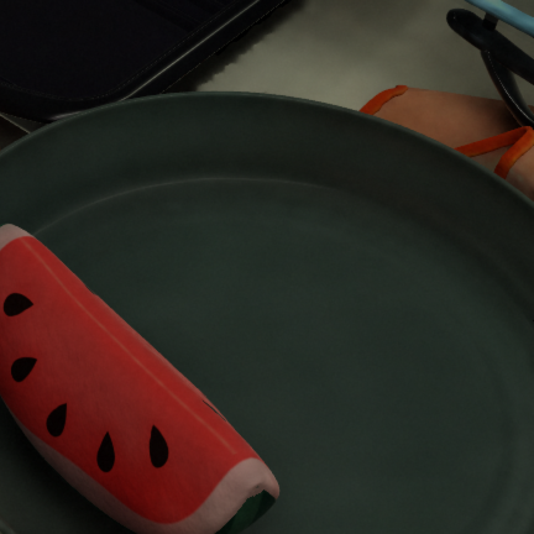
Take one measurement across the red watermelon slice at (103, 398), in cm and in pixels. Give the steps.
Actual size ~ 5.1 cm
Opposite edges: (45, 461), (153, 346)
Size in the image = sqrt((153 - 45)**2 + (461 - 346)**2) = 158 px
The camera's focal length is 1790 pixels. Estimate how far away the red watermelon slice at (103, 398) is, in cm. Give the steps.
Distance from the camera = focal length * actual size / size in the image = 1790 * 5.1 / 158 = 57.8 cm
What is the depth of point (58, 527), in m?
0.58
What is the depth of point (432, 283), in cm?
66.7
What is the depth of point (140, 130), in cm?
68.5
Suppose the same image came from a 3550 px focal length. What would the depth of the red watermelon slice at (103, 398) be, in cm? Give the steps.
Distance from the camera = focal length * actual size / size in the image = 3550 * 5.1 / 158 = 114.6 cm
